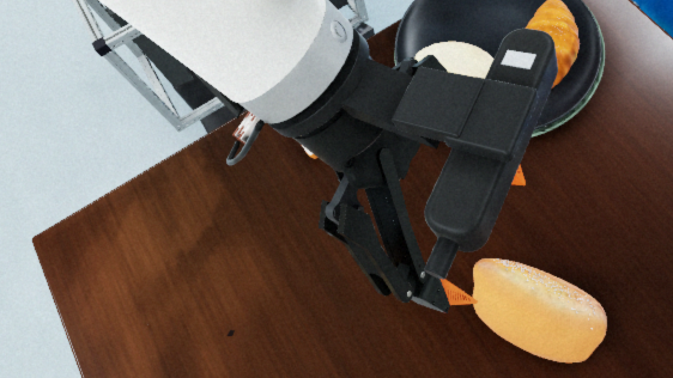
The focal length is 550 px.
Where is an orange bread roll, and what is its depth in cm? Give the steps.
Pixel: (535, 319)
Endpoints: (474, 284), (602, 340)
Span in pixels = sqrt((602 - 474)^2 + (340 - 284)^2) = 140 px
Real span ≈ 13.3 cm
Depth = focal length * real span / span in pixels = 550 * 13.3 / 140 = 52.2 cm
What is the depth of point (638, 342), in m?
0.563
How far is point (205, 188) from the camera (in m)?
0.681
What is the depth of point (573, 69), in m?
0.678
